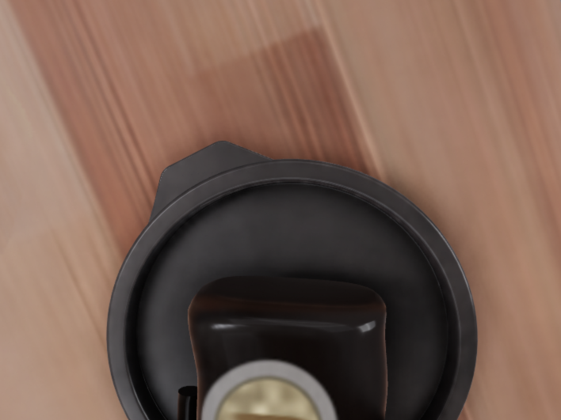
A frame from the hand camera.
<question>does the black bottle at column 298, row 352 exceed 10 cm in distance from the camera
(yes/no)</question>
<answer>no</answer>
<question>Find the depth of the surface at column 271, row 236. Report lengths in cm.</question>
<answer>~10 cm</answer>
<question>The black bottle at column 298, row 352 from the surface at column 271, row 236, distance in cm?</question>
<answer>~3 cm</answer>
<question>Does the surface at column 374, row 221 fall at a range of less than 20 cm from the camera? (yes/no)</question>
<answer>yes</answer>
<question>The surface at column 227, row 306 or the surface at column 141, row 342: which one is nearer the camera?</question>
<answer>the surface at column 227, row 306</answer>
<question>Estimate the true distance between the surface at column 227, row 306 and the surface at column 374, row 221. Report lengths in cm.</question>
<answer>~4 cm</answer>
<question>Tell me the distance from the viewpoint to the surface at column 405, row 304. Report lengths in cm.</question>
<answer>~10 cm</answer>
